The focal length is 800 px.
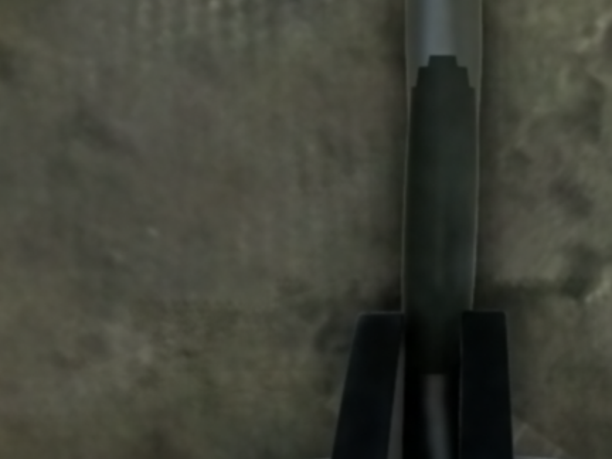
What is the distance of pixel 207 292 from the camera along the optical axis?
0.483ft

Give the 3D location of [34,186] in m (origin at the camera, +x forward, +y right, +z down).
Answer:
(0.153, -0.046, -0.008)

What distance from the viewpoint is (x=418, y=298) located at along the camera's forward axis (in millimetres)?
125

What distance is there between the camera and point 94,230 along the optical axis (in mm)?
151

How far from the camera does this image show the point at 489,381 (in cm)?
11.1

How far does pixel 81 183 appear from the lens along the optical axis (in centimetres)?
15.1

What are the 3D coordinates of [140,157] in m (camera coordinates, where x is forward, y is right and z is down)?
(0.149, -0.028, -0.013)

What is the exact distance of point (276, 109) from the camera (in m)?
0.14

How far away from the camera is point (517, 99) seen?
0.441 ft

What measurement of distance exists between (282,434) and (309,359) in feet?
0.05

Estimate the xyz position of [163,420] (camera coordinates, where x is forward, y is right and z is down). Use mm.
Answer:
(150, -24, 33)

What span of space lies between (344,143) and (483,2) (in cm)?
3.5

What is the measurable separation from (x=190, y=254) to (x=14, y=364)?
0.04 metres

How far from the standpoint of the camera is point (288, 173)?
0.14 meters

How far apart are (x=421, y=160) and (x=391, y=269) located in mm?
26

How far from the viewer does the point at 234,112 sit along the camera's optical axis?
0.14 m

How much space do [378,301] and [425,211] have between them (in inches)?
1.00
